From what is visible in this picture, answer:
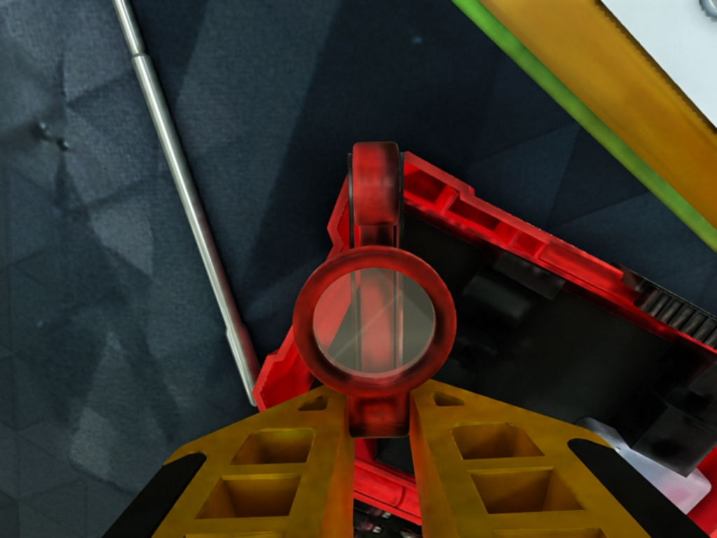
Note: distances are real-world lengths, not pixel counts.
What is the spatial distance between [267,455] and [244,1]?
10.9 centimetres

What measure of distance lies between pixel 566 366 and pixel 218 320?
0.359ft

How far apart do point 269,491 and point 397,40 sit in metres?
0.107

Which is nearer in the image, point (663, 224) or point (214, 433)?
point (214, 433)

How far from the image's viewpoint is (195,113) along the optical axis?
120mm

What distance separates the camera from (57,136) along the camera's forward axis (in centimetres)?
12.3

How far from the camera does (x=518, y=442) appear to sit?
0.224ft

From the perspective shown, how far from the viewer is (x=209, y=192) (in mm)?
126

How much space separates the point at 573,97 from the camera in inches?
4.52

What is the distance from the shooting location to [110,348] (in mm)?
143

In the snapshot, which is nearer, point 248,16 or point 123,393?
point 248,16

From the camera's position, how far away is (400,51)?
114 mm

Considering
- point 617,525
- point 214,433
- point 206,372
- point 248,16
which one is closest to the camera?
point 617,525

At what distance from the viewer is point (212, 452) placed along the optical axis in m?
0.065

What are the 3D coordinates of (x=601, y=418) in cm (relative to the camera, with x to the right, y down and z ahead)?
(7.7, 4.7, 13.7)

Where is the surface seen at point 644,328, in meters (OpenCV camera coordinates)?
(0.085, 0.018, 0.128)

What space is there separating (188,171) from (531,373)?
0.387 feet
